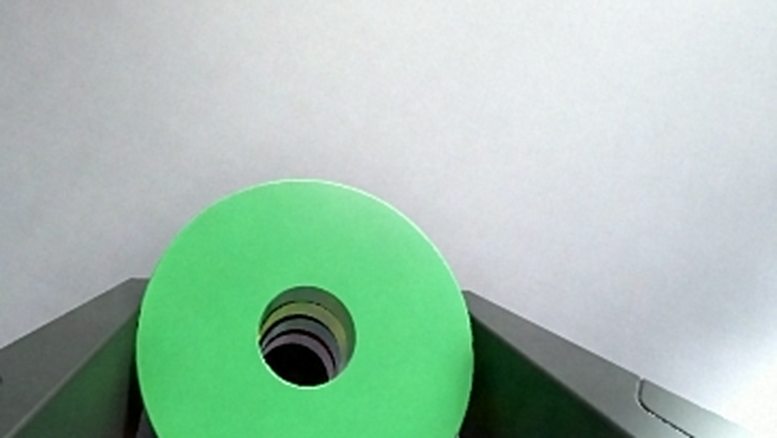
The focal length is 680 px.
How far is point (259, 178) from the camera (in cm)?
13.5
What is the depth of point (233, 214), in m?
0.096
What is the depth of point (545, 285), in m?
0.129
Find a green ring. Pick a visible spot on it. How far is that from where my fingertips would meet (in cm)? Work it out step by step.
Where the fingertips would meet: pixel (284, 317), depth ≈ 10.6 cm
Green ring: pixel (400, 404), depth ≈ 8.6 cm
Forward = object depth - fingertip depth = 8.6 - 10.6 = -2.0 cm
Right of the fingertips ≈ 1.5 cm
Down from the fingertips ≈ 0.5 cm
Total distance = √(forward² + right² + down²) = √((-2.0)² + 1.5² + 0.5²) = 2.5 cm
